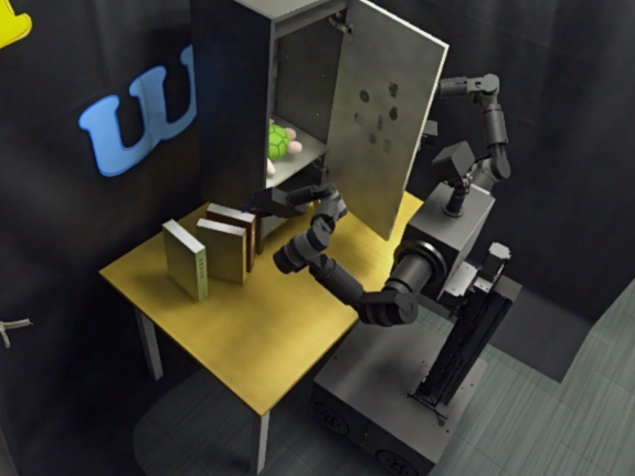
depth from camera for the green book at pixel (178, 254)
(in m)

Measured from the camera, the green book at pixel (178, 254) is 1.79 m away.

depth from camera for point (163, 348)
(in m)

Measured from the camera, point (163, 348) is 2.57 m away.

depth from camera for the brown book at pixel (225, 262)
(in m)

Measured from the camera, the brown book at pixel (225, 262) is 1.88 m away.

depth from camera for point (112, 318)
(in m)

Measured from the camera, point (112, 318) is 2.29 m away.

